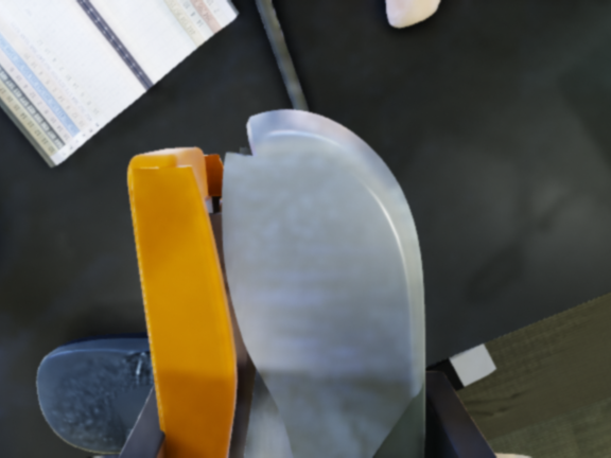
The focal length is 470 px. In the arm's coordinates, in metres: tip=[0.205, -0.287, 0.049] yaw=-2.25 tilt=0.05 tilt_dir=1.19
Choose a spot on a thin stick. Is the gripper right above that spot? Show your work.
Thin stick: pixel (292, 89)
Where the gripper would land: (299, 389)
Offset right in the picture ≈ -0.007 m
Offset up in the picture ≈ 0.088 m
Picture right, in the arm's axes = (cos(yaw), sin(yaw)) = (cos(-2.25), sin(-2.25)) = (-0.628, -0.778)
Picture up, in the arm's axes = (-sin(yaw), cos(yaw)) = (0.778, -0.628)
Move = offset right · picture right + offset up · picture up = -0.007 · (-0.628, -0.778) + 0.088 · (0.778, -0.628) = (0.073, -0.050) m
New position = tip + move = (0.205, -0.287) + (0.073, -0.050) = (0.278, -0.337) m
Length of the move = √(0.073² + (-0.050)²) = 0.088 m
Lined up (within 0.02 m)? 0.088 ≥ 0.02, so no
